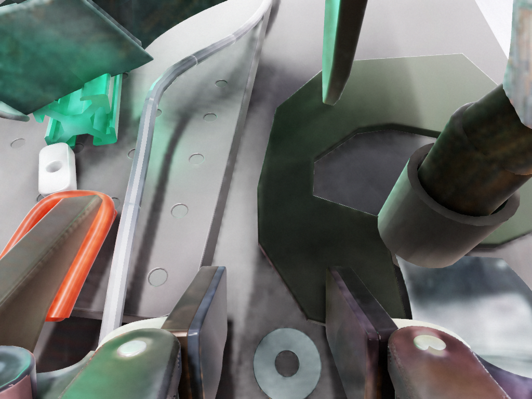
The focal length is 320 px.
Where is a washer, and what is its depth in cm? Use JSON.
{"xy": [265, 365], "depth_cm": 9.6}
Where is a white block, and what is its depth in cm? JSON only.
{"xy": [56, 159], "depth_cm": 12.1}
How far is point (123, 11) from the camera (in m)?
0.111
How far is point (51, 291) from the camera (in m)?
0.083
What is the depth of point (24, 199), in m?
0.118
